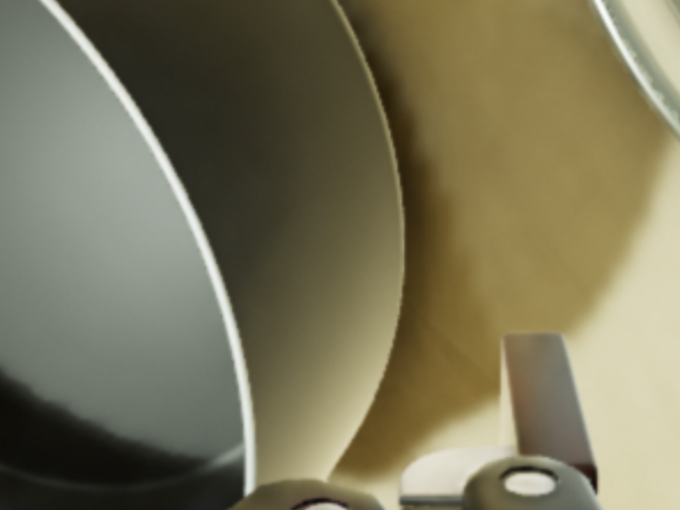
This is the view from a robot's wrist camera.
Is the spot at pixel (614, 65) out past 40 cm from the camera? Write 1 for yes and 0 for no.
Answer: 0
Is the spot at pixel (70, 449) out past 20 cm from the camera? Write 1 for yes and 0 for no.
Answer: 1
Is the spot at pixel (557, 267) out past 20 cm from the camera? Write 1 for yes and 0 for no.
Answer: 1
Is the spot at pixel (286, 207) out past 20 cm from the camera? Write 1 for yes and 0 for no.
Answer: 1
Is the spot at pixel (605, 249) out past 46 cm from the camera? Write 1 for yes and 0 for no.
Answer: 0
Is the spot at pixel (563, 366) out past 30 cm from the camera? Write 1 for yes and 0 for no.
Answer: 0
